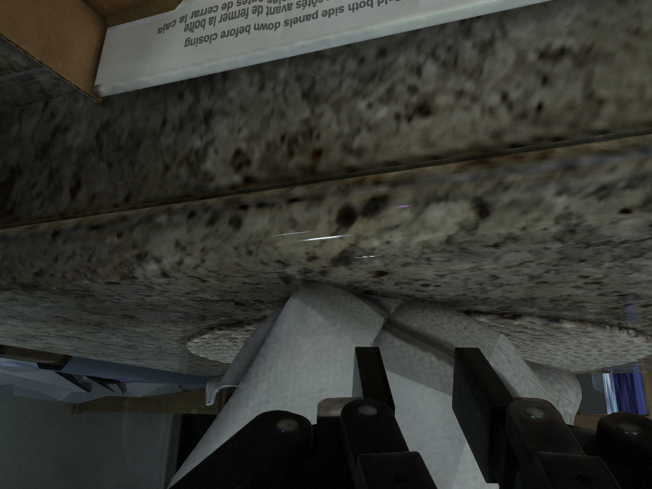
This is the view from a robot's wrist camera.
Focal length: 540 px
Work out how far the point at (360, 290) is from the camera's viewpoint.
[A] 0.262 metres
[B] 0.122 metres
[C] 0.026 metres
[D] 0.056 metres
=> A
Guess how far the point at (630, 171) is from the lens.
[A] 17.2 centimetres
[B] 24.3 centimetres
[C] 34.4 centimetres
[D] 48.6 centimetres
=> A
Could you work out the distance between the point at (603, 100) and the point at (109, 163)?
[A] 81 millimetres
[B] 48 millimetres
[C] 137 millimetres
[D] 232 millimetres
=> D
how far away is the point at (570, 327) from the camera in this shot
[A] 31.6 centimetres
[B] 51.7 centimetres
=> A
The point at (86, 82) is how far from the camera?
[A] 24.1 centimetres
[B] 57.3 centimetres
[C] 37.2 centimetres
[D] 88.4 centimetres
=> A
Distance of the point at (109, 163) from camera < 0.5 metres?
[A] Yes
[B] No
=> A
